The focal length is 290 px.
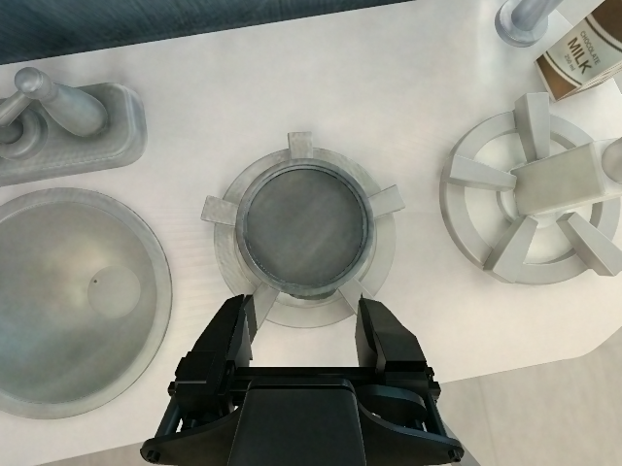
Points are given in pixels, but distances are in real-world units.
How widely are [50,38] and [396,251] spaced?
0.977 ft

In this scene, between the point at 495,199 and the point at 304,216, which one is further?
the point at 495,199

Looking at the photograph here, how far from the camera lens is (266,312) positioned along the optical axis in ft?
0.61

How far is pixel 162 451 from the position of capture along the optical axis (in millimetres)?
89

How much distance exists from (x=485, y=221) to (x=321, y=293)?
6.10 inches

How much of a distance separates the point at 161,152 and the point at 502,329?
0.936 feet

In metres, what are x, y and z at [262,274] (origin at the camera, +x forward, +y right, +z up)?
(0.132, -0.022, -0.019)

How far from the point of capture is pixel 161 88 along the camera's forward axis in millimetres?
221

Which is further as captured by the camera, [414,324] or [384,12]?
[384,12]

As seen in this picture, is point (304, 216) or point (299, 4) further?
point (299, 4)

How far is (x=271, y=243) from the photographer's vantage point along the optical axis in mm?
136

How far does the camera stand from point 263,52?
0.739 feet

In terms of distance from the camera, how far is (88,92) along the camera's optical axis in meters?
0.21

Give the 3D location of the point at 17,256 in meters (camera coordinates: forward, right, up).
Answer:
(0.231, -0.236, -0.019)

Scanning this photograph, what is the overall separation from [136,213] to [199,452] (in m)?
0.18

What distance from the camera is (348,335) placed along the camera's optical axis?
20.7 cm

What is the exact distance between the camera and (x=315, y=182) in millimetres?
140
